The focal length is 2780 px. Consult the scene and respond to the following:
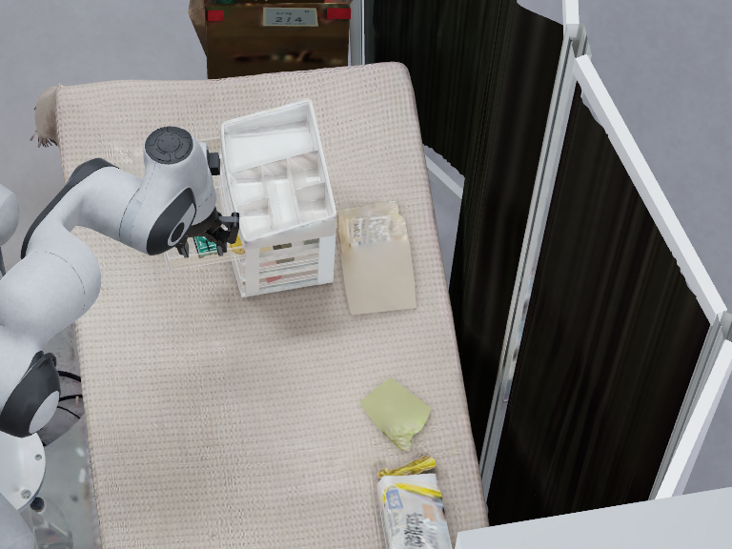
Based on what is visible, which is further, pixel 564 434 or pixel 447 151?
pixel 447 151

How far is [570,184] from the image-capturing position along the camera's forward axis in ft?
12.209

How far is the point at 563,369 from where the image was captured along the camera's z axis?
4136mm

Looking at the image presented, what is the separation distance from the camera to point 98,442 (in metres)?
4.379

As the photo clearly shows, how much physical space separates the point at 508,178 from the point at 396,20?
103.2 cm

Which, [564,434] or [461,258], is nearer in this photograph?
[564,434]

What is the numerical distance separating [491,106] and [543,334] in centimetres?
36.0

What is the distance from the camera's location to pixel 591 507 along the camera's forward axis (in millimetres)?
4275

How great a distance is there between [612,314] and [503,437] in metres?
0.902

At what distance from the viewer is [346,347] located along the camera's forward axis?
446.4 cm

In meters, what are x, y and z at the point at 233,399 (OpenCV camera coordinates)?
(-0.210, 0.199, 4.419)

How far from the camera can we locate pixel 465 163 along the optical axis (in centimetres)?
522.4

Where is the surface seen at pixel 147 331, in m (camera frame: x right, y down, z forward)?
(-0.351, 0.091, 4.463)

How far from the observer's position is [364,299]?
4486 mm

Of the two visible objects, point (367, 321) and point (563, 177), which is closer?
point (563, 177)

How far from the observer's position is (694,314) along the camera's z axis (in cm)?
345.9

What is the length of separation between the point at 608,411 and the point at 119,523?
0.825 meters
